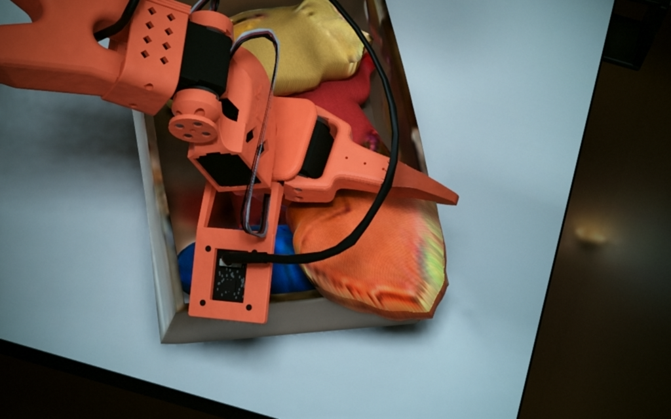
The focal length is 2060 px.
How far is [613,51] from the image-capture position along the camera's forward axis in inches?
54.43

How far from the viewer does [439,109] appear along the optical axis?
1265 millimetres

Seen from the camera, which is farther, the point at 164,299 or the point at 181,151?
the point at 181,151

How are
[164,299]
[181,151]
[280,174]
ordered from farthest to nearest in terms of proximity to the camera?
1. [181,151]
2. [164,299]
3. [280,174]

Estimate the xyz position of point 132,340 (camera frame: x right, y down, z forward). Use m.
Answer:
(-0.116, 0.074, 1.172)

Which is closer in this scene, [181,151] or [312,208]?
[312,208]

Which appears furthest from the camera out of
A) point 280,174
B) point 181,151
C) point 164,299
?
point 181,151

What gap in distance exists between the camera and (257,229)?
1155 mm

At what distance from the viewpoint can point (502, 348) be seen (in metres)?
1.197

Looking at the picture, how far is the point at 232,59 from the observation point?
1.043m

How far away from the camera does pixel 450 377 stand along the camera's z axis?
1184mm

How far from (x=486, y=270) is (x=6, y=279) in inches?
11.03

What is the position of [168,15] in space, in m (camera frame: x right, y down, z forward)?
(-0.082, -0.095, 1.007)

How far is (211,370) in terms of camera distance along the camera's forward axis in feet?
3.835

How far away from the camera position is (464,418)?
1174mm

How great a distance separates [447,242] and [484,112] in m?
0.094

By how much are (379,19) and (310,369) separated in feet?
0.695

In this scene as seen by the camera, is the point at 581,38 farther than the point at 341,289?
Yes

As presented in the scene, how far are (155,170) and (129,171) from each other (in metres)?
0.072

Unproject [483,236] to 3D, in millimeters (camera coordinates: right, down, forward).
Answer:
(88, 16, 1229)

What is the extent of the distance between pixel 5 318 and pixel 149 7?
25.0 centimetres

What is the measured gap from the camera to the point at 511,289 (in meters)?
1.215

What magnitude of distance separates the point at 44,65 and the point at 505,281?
14.01 inches
